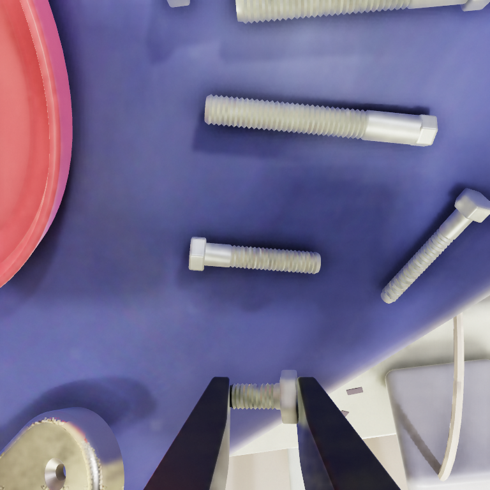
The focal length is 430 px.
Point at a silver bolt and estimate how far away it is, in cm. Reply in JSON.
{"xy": [279, 395], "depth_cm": 9.7}
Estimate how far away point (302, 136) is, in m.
0.091
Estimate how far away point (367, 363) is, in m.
0.137
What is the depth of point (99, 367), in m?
0.135
